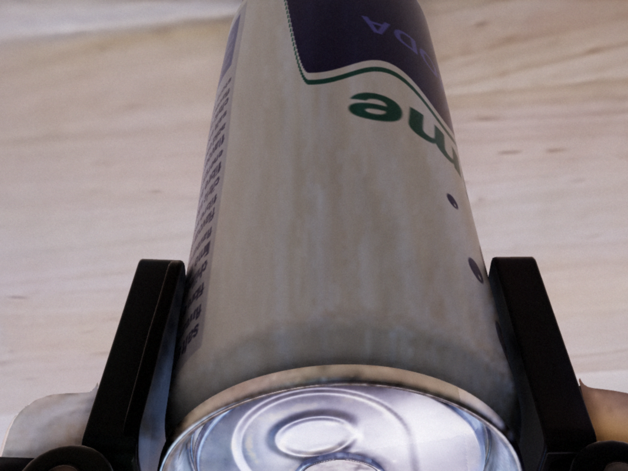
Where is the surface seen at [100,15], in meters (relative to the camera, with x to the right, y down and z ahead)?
(-0.063, -0.065, 0.233)

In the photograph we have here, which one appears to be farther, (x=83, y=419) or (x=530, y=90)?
(x=530, y=90)

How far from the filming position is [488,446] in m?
0.11

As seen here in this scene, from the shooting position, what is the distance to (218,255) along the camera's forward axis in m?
0.12

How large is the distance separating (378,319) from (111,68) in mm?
171

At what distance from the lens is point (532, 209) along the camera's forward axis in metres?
0.28

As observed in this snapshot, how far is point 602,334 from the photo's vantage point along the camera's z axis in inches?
12.41

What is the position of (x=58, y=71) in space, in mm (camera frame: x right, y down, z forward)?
(-79, -50, 244)

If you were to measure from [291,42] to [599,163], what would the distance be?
14.7 centimetres

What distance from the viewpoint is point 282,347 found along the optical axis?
0.326 feet

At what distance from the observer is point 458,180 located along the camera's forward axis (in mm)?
140

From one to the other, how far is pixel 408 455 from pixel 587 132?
0.590ft

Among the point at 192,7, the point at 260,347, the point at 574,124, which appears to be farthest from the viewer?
the point at 574,124

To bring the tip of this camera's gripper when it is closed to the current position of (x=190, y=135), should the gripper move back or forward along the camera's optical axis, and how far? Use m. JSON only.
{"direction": "forward", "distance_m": 0.118}

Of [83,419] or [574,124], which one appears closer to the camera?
[83,419]

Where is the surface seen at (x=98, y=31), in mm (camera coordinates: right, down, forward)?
(-64, -61, 236)

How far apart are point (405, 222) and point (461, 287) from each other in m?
0.01

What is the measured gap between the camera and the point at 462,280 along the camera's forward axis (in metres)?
0.11

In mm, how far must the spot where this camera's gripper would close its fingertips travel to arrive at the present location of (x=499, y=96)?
133

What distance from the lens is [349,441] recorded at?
0.11m

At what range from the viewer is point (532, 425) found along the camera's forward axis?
108 millimetres

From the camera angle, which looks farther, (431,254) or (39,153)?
(39,153)

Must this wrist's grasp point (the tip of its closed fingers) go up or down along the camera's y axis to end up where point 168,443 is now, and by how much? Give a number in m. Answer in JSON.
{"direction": "down", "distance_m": 0.018}

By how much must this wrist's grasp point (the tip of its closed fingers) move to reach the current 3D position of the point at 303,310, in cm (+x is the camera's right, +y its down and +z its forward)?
(-0.6, 0.1, -3.8)

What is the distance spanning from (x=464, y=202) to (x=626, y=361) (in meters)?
0.22

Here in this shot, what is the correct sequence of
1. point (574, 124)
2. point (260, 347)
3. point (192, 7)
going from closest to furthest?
1. point (260, 347)
2. point (192, 7)
3. point (574, 124)
